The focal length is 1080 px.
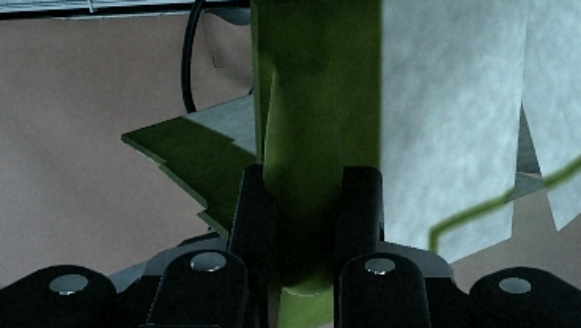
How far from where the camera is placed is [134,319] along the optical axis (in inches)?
5.92

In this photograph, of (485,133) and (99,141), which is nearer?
(485,133)

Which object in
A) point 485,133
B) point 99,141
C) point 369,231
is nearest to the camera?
point 369,231

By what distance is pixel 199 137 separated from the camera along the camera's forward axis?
414mm

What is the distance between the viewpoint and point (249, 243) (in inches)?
6.45

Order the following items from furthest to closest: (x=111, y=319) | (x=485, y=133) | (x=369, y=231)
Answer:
(x=485, y=133)
(x=369, y=231)
(x=111, y=319)

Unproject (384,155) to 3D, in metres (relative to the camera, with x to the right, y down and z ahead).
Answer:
(0.019, -0.002, 0.216)

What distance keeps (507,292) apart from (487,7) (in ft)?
0.324

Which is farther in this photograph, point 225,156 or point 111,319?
point 225,156

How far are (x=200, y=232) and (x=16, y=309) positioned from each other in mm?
1033

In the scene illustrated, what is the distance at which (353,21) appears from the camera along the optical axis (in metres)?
0.194

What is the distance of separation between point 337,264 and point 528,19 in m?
0.112

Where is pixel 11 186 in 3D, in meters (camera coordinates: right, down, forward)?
(-0.339, 0.028, 1.334)

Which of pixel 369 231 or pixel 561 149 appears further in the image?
pixel 561 149

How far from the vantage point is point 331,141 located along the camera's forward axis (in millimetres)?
180

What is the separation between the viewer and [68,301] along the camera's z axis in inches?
5.68

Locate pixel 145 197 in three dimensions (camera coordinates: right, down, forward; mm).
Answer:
(-160, 37, 1204)

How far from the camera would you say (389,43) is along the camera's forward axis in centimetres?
20.7

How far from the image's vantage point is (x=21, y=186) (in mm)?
1324

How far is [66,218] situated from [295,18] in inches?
44.90

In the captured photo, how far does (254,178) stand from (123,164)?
1.035 meters

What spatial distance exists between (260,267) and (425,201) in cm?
8.3

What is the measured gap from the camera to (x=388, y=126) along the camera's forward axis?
0.215 m
